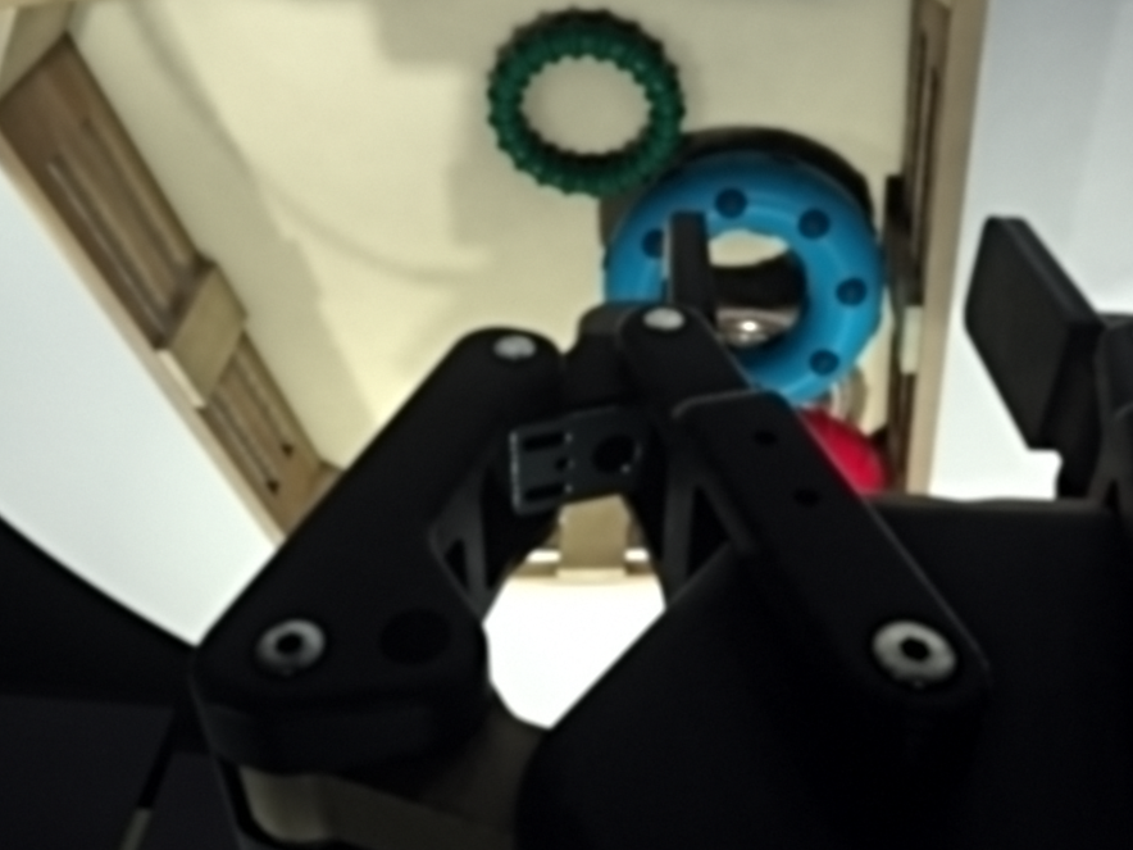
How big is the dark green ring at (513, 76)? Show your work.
Real size ≈ 6.0 cm
Edge pixels: (489, 101), (684, 117)
Size in pixels = sqrt((684 - 489)^2 + (117 - 101)^2) = 196 px
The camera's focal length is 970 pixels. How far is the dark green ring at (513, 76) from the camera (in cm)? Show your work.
Distance from the camera = focal length * real size / size in pixels = 970 * 6.0 / 196 = 29.7 cm
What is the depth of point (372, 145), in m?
0.33
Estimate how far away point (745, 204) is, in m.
0.30
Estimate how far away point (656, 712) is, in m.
0.08
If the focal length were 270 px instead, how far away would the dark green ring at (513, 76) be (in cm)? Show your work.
Distance from the camera = focal length * real size / size in pixels = 270 * 6.0 / 196 = 8.3 cm
